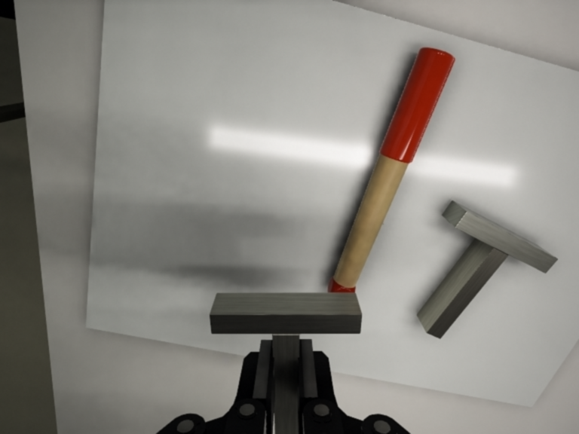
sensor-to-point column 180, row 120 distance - 17.6 cm
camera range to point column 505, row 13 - 16.7 cm
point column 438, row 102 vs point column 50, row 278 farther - point column 50, row 278
